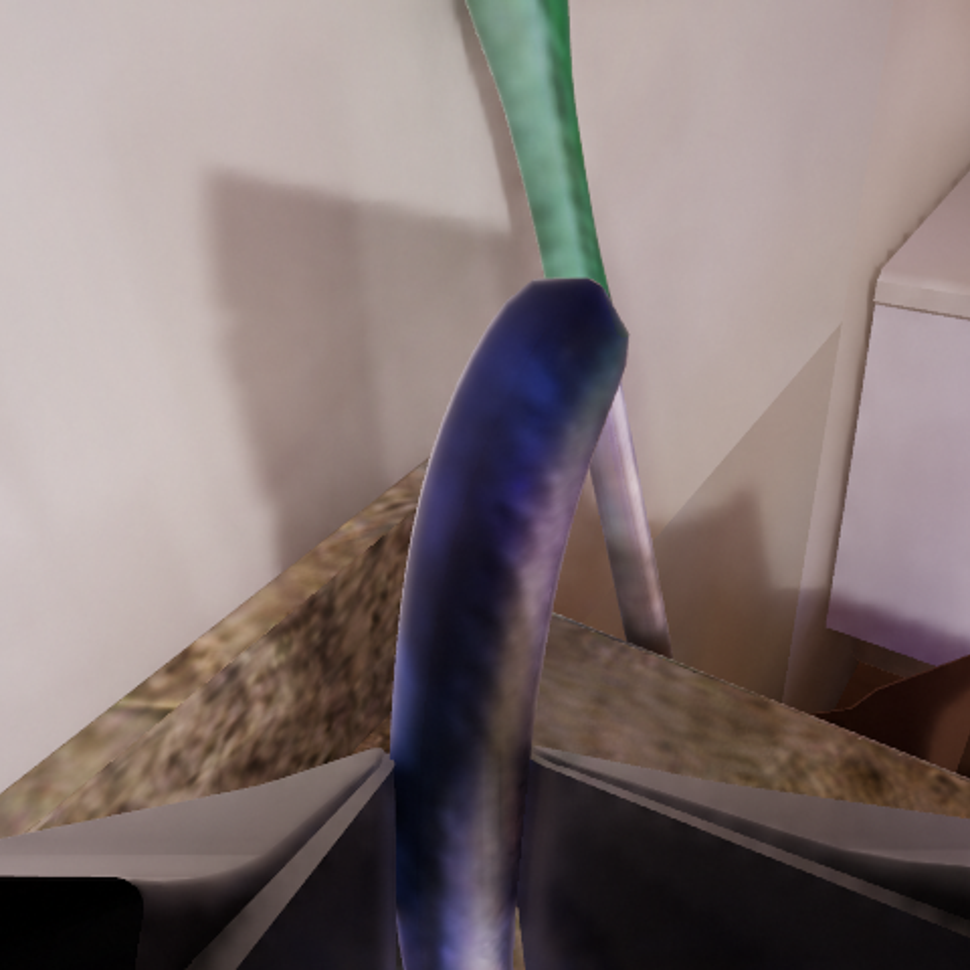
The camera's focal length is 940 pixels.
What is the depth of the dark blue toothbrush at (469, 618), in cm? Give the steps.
Physical span: about 1.1 cm
Opposite edges: (400, 605), (547, 633)
Apparent span = sqrt((547 - 400)^2 + (633 - 605)^2) = 150 px
Depth = focal length * physical span / apparent span = 940 * 1.1 / 150 = 6.9 cm
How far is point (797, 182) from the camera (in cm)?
62.3
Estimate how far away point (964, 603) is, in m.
0.96
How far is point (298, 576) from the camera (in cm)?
31.4
